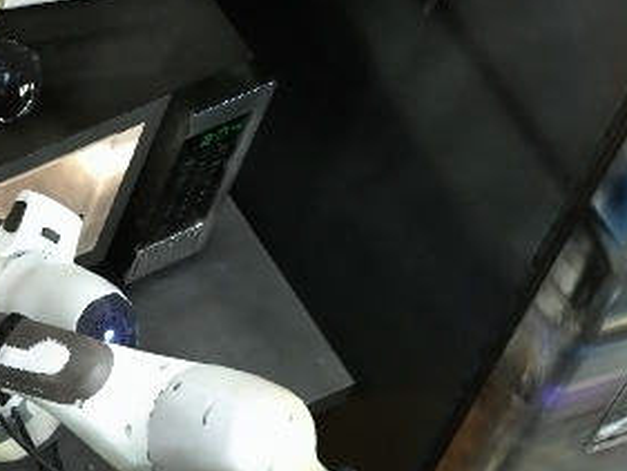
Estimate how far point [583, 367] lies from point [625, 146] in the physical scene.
About 0.9ft apart.
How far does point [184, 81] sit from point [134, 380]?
Straight line: 1.5ft.
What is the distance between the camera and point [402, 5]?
Point [402, 5] sits about 10.5ft away.
